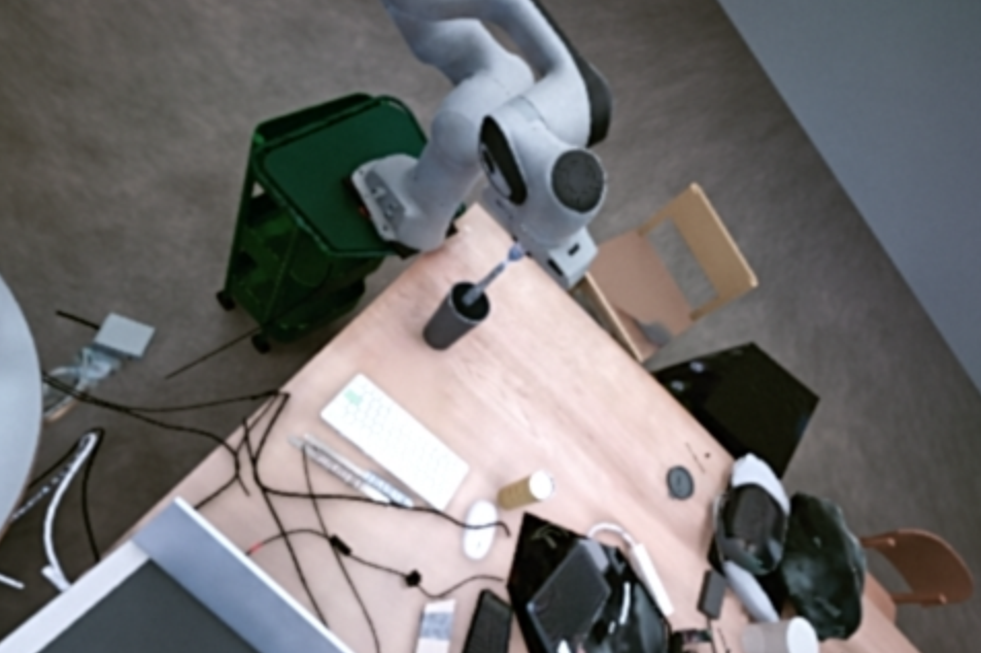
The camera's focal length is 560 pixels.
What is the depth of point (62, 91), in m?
1.623
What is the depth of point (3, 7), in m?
1.609
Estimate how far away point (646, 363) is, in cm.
261.1
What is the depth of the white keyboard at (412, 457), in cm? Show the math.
Real size: about 27.2 cm
Endpoints: (340, 395), (453, 492)
Size in pixels = sqrt((453 - 340)^2 + (492 - 395)^2) = 149 px
Depth = focal length * real size / size in pixels = 560 * 27.2 / 149 = 102.2 cm
